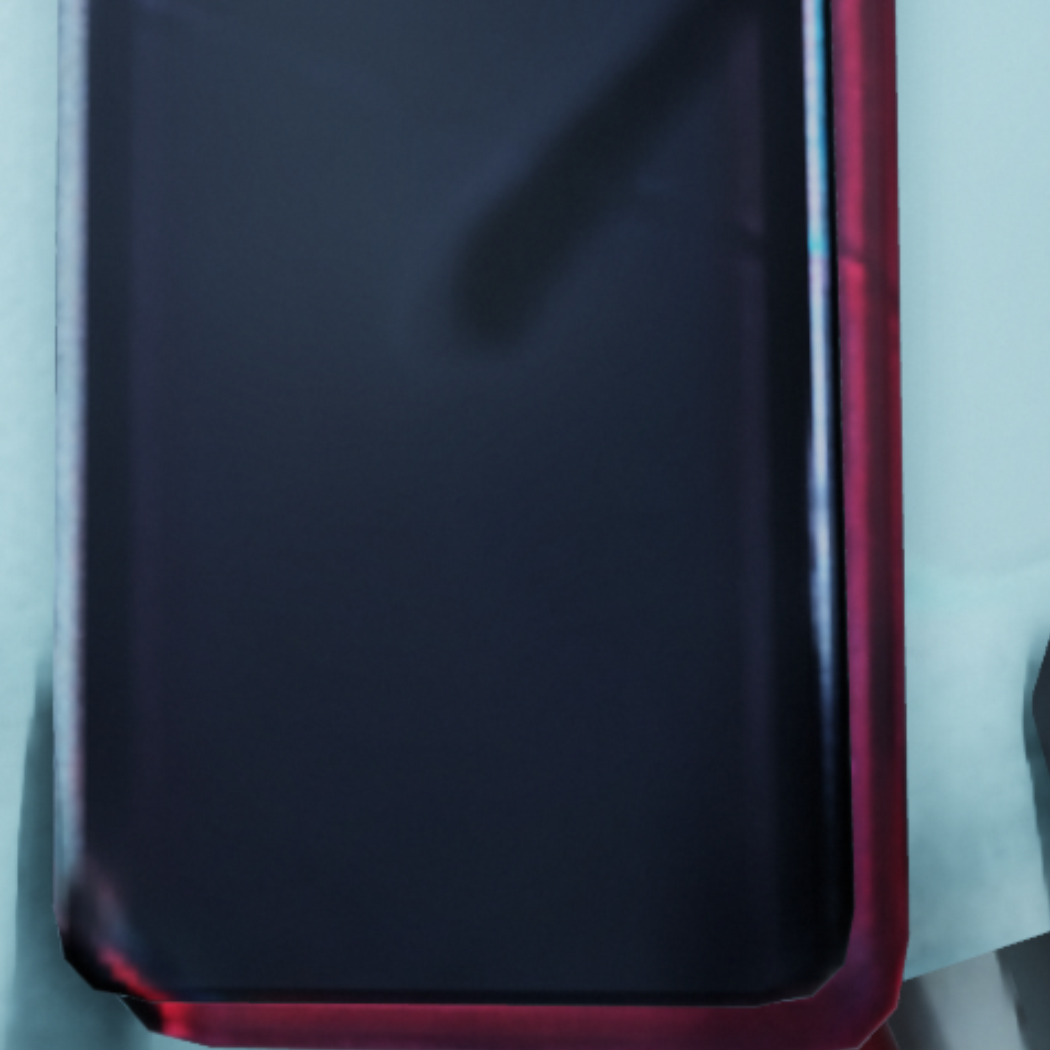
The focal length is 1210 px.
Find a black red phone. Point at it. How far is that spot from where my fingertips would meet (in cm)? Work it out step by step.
Where the fingertips would meet: at (499, 652), depth ≈ 11.1 cm
Black red phone: at (402, 409), depth ≈ 11.8 cm
Forward = object depth − fingertip depth = 11.8 − 11.1 = 0.7 cm
Right of the fingertips ≈ -0.9 cm
Down from the fingertips ≈ -2.2 cm
Straight-line distance = √(forward² + right² + down²) = √(0.7² + (-0.9)² + (-2.2)²) = 2.5 cm
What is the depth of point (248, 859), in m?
0.117
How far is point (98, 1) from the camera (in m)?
0.122
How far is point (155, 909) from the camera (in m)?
0.117
